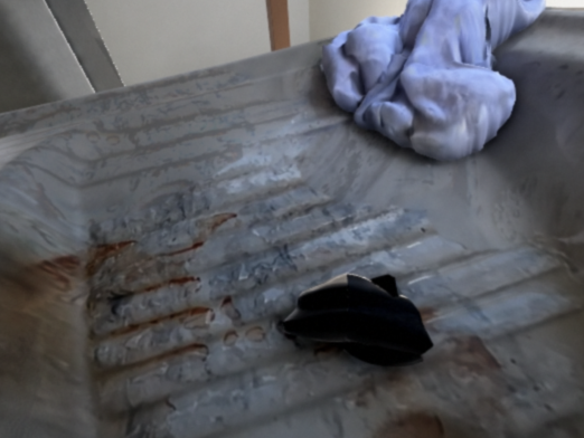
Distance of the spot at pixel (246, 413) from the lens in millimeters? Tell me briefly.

About 161 mm.

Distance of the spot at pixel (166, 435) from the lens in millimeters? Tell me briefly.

About 156 mm.

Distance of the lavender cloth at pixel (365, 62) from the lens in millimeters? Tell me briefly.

About 285 mm.

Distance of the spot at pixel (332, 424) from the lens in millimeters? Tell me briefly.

About 161 mm.

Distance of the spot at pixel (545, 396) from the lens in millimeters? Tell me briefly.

About 173 mm.

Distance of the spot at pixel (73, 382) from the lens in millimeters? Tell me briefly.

About 163 mm.

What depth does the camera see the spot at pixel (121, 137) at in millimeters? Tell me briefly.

279 mm.

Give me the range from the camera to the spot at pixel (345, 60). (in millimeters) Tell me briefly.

The camera is 293 mm from the spot at pixel (345, 60).

